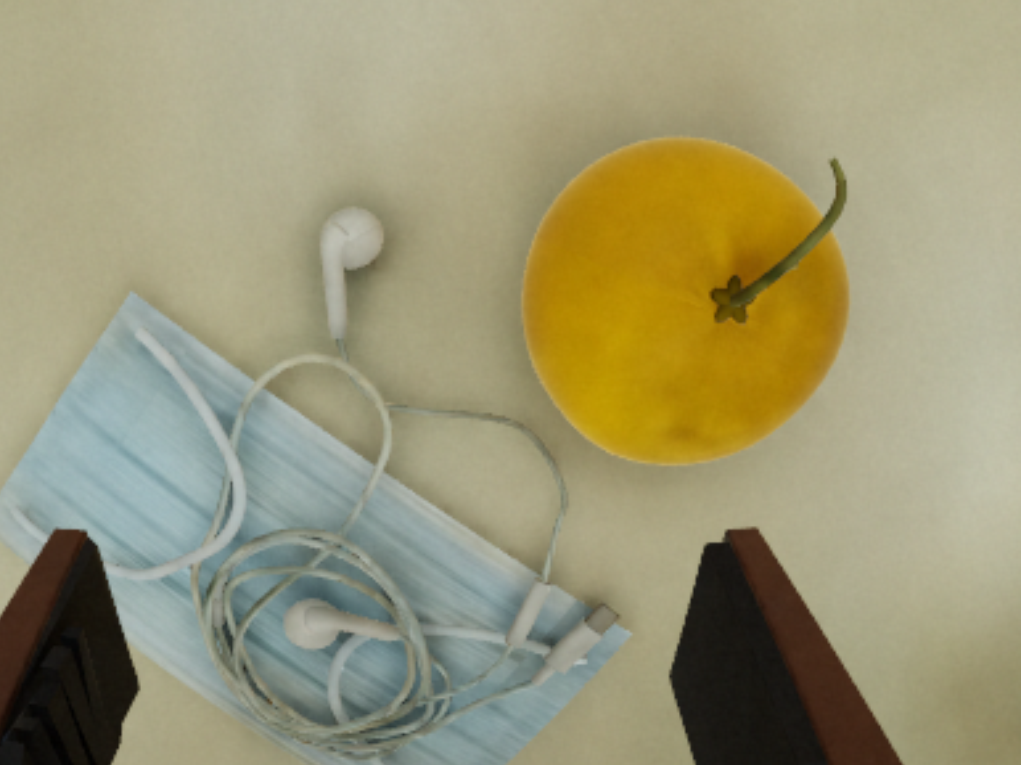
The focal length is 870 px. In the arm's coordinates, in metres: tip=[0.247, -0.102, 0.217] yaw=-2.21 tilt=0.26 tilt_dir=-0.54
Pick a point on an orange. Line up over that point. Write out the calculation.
Orange: pixel (683, 239)
Spot straight below the gripper: (416, 377)
Offset right in the picture: about 0.052 m
Offset up in the picture: about 0.042 m
Picture right, in the arm's axes = (cos(yaw), sin(yaw)) = (cos(-2.21), sin(-2.21)) = (-0.597, -0.803)
Picture up, in the arm's axes = (-sin(yaw), cos(yaw)) = (0.803, -0.597)
Move = offset right * picture right + offset up * picture up = 0.052 * (-0.597, -0.803) + 0.042 * (0.803, -0.597) = (0.003, -0.067) m
Goal = tip + move = (0.247, -0.102) + (0.003, -0.067) = (0.250, -0.169) m
Distance to move = sqrt(0.003^2 + (-0.067)^2) = 0.067 m
Lined up before the move (within 0.02 m)? 0.067 >= 0.02, so no
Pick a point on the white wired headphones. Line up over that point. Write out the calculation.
White wired headphones: pixel (339, 247)
Spot straight below the gripper: (416, 377)
Offset right in the picture: about -0.018 m
Offset up in the picture: about 0.036 m
Picture right, in the arm's axes = (cos(yaw), sin(yaw)) = (cos(-2.21), sin(-2.21)) = (-0.597, -0.803)
Picture up, in the arm's axes = (-sin(yaw), cos(yaw)) = (0.803, -0.597)
Move = offset right * picture right + offset up * picture up = -0.018 * (-0.597, -0.803) + 0.036 * (0.803, -0.597) = (0.040, -0.007) m
Goal = tip + move = (0.247, -0.102) + (0.040, -0.007) = (0.287, -0.109) m
Distance to move = sqrt(0.040^2 + (-0.007)^2) = 0.041 m
Lined up before the move (within 0.02 m)? 0.041 >= 0.02, so no
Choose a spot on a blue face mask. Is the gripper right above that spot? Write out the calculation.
Blue face mask: pixel (130, 453)
Spot straight below the gripper: (416, 377)
Offset right in the picture: about -0.079 m
Offset up in the picture: about -0.023 m
Picture right, in the arm's axes = (cos(yaw), sin(yaw)) = (cos(-2.21), sin(-2.21)) = (-0.597, -0.803)
Picture up, in the arm's axes = (-sin(yaw), cos(yaw)) = (0.803, -0.597)
Move = offset right * picture right + offset up * picture up = -0.079 * (-0.597, -0.803) + (-0.023) * (0.803, -0.597) = (0.029, 0.077) m
Goal = tip + move = (0.247, -0.102) + (0.029, 0.077) = (0.276, -0.025) m
Distance to move = sqrt(0.029^2 + 0.077^2) = 0.082 m
Lined up (within 0.02 m)? 0.082 >= 0.02, so no
